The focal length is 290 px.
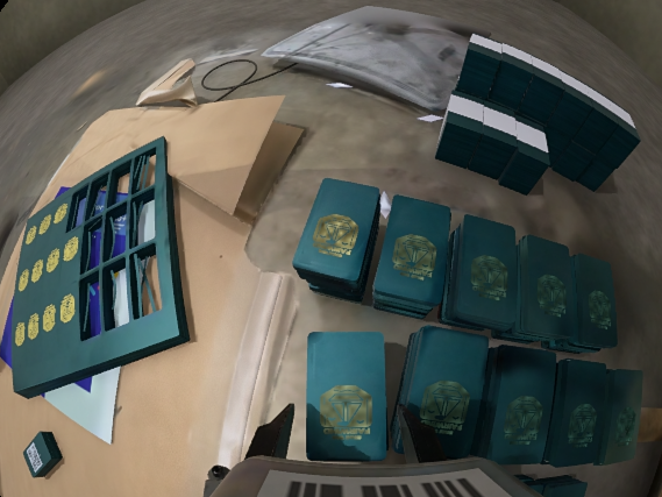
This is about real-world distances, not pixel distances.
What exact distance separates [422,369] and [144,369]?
0.913ft

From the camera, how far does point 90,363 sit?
0.230 m

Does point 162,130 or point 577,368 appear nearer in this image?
point 577,368

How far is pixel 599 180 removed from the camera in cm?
30.9

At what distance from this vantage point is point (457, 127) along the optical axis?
301mm

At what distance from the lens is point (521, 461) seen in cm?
13.4

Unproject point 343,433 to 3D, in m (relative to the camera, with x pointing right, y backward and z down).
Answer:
(0.007, -0.158, 0.116)

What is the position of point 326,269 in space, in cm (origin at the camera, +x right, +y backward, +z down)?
(-0.3, -21.3, 1.5)

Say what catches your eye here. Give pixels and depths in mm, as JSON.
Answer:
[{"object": "dark teal block", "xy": [514, 68], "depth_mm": 270}, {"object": "gray plastic sheet", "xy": [372, 55], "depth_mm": 458}]

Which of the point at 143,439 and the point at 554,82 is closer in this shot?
the point at 143,439

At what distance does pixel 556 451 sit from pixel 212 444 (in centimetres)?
29.7

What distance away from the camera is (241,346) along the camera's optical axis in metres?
0.262

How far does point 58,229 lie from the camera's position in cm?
31.9

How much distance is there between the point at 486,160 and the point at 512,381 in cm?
27.1

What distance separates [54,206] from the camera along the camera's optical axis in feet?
1.128

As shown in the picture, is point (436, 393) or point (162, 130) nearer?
point (436, 393)

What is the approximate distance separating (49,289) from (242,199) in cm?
32.1

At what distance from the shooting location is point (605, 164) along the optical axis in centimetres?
28.3
